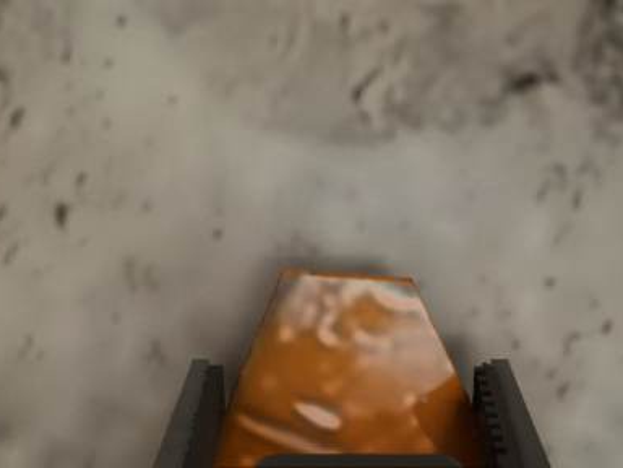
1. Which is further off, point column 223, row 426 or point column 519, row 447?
point column 223, row 426
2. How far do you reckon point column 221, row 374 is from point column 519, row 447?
0.064 m
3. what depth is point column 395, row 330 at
0.206 m
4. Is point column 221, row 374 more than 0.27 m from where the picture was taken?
nope
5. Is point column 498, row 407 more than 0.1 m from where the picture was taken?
yep
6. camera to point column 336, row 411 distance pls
0.209 m
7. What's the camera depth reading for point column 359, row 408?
0.209 m
